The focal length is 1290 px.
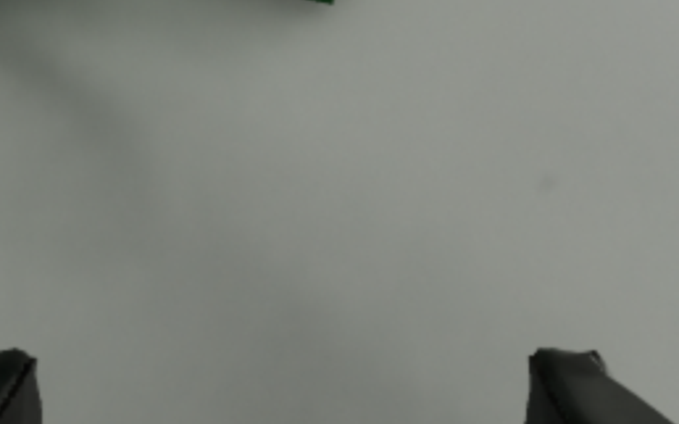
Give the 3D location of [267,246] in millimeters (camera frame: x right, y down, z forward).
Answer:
(-18, 8, 318)

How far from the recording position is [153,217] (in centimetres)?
32.0

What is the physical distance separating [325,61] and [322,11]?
1.5 cm

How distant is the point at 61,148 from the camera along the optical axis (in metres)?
0.326

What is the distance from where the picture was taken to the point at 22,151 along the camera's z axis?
326 mm

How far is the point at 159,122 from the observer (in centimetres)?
32.9

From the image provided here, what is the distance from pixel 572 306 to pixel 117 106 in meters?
0.125

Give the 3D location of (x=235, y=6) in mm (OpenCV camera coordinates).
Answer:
(-28, -55, 340)

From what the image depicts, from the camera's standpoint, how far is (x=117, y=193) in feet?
1.057

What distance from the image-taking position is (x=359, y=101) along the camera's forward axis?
0.331 metres

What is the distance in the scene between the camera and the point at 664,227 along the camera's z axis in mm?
321

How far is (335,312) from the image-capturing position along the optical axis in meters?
0.313

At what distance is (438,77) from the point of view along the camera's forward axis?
334 millimetres

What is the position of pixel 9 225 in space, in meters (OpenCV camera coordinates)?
(-0.082, 0.003, 0.319)
